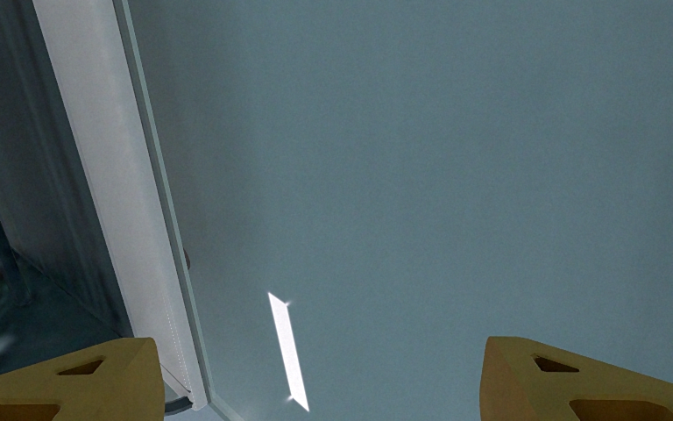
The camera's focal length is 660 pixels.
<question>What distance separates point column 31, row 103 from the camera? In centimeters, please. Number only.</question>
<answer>21.9</answer>
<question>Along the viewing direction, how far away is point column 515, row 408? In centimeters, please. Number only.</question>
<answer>8.0</answer>
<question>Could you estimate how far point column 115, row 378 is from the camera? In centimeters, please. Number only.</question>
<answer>7.9</answer>
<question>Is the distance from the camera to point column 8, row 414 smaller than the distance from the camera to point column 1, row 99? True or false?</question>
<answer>True.</answer>
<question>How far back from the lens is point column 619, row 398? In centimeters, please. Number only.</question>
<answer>7.4</answer>
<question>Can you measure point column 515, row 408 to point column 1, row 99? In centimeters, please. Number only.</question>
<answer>22.0</answer>
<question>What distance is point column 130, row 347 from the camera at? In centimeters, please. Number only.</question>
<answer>8.9</answer>
